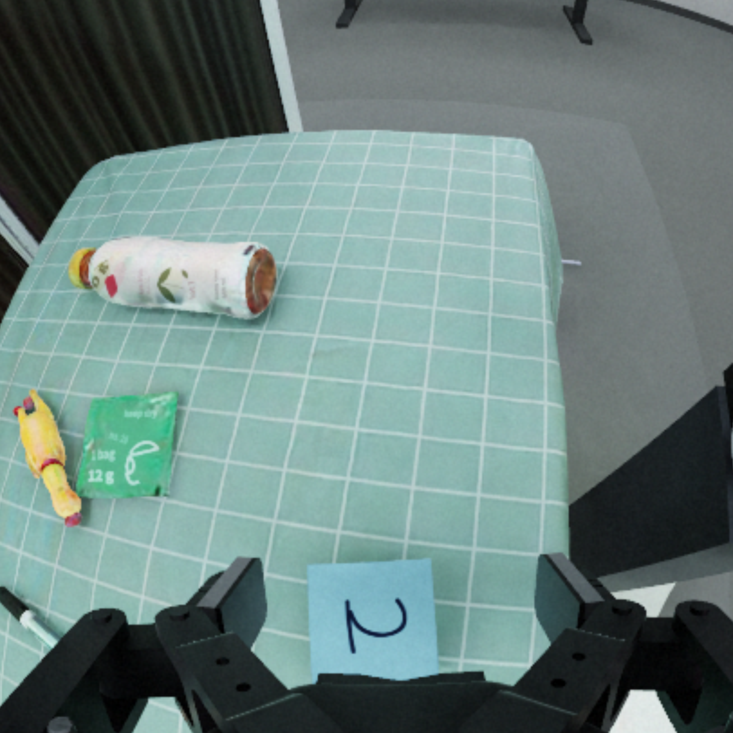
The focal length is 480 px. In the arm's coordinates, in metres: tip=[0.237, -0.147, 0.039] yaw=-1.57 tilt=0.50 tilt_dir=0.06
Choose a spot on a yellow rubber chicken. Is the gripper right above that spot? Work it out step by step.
Yellow rubber chicken: at (38, 426)
Spot straight below the gripper: (406, 592)
Error right in the image ≈ -0.309 m
Error up in the image ≈ 0.114 m
Image right, in the arm's axes = (cos(yaw), sin(yaw)) = (cos(-1.57), sin(-1.57)) = (0.001, -1.000)
Image up, in the arm's axes = (-sin(yaw), cos(yaw)) = (1.000, 0.001)
Move = error right × image right + error up × image up = -0.309 × (0.001, -1.000) + 0.114 × (1.000, 0.001) = (0.114, 0.309) m
New position = tip + move = (0.237, -0.147) + (0.114, 0.309) = (0.351, 0.162) m
Distance to move = √(0.114² + 0.309²) = 0.329 m
Lined up (within 0.02 m)? 0.329 ≥ 0.02, so no
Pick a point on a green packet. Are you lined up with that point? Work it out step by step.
Green packet: at (112, 426)
Spot straight below the gripper: (406, 592)
Error right in the image ≈ -0.244 m
Error up in the image ≈ 0.123 m
Image right, in the arm's axes = (cos(yaw), sin(yaw)) = (cos(-1.57), sin(-1.57)) = (0.001, -1.000)
Image up, in the arm's axes = (-sin(yaw), cos(yaw)) = (1.000, 0.001)
Move = error right × image right + error up × image up = -0.244 × (0.001, -1.000) + 0.123 × (1.000, 0.001) = (0.123, 0.244) m
New position = tip + move = (0.237, -0.147) + (0.123, 0.244) = (0.360, 0.097) m
Distance to move = √(0.123² + 0.244²) = 0.273 m
Lined up (within 0.02 m)? 0.273 ≥ 0.02, so no
